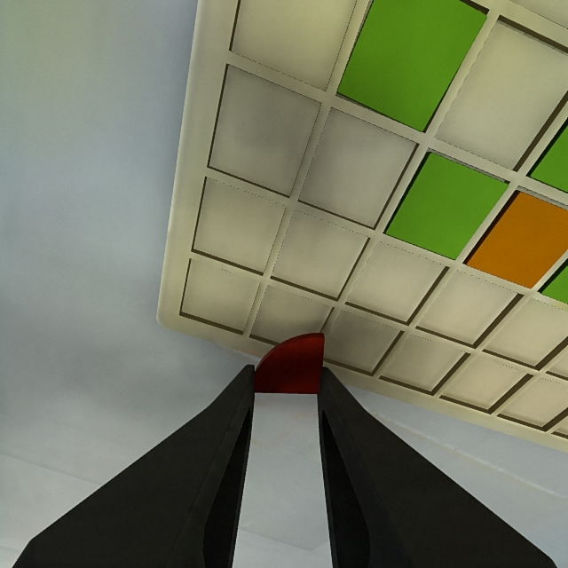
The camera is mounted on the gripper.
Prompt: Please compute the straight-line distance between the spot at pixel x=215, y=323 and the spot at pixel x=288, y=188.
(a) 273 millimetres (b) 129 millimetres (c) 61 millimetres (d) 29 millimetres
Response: (c)

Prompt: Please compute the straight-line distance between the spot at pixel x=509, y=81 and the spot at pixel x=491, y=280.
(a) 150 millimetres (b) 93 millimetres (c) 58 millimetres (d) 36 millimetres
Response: (c)

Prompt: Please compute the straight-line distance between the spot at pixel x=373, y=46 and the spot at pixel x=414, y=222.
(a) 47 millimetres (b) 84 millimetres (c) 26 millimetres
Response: (a)

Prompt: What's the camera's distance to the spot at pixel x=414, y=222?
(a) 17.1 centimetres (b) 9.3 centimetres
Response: (b)

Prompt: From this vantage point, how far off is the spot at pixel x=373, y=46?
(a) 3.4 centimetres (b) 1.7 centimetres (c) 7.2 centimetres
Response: (c)

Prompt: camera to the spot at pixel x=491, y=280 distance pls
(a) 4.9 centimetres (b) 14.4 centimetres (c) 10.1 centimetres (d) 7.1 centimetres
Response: (c)

